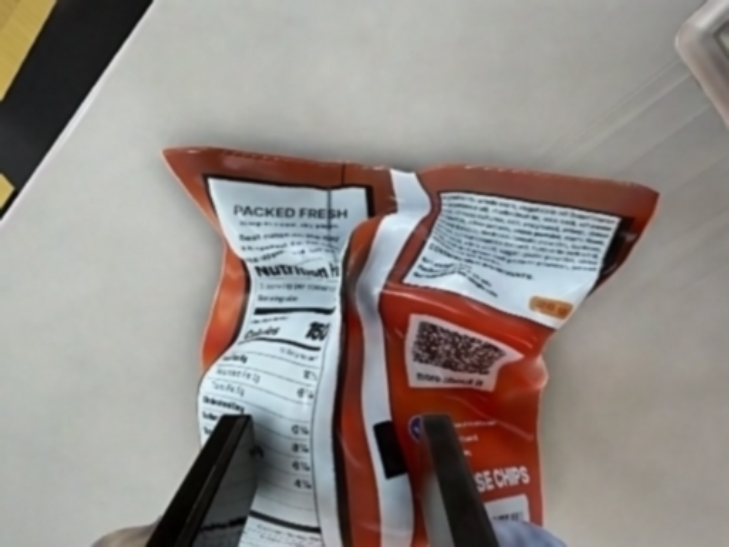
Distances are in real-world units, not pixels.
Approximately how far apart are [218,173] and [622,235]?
0.106 meters

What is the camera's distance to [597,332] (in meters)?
0.129

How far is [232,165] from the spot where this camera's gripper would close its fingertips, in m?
0.078

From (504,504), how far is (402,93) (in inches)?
4.84

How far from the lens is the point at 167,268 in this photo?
0.396 feet

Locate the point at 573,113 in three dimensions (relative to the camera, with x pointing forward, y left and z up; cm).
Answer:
(10.7, -6.5, 5.0)

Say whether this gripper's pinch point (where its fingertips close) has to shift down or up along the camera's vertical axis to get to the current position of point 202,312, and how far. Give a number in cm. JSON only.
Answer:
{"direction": "up", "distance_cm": 2.8}

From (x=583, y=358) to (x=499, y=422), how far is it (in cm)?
4.8

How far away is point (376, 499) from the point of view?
0.265 ft

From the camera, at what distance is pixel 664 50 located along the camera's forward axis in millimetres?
103

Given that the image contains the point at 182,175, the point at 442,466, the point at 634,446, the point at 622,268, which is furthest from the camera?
the point at 634,446

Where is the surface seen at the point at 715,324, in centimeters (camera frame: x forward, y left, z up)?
(12.8, -13.0, -1.9)

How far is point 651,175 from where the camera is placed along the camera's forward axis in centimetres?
11.3

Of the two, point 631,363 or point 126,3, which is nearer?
point 631,363

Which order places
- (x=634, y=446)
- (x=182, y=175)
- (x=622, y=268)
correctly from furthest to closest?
(x=634, y=446)
(x=622, y=268)
(x=182, y=175)

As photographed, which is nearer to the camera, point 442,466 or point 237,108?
point 442,466

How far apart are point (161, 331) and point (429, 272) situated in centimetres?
10.1

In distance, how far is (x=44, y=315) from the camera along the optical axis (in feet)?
0.411

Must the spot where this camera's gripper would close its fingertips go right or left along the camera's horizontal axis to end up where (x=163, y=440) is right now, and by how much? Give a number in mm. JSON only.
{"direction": "left", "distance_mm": 76}

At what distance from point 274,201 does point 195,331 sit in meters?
0.061

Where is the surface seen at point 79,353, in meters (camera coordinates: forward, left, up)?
(0.130, 0.107, -0.030)

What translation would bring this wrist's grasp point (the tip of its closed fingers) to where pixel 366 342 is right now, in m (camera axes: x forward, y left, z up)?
(0.001, -0.007, 0.025)

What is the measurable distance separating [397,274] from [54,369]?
0.137 m

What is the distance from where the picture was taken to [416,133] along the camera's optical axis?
4.28 inches

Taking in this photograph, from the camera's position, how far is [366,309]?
0.305ft

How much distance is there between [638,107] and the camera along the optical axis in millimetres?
107

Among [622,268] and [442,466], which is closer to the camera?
[442,466]
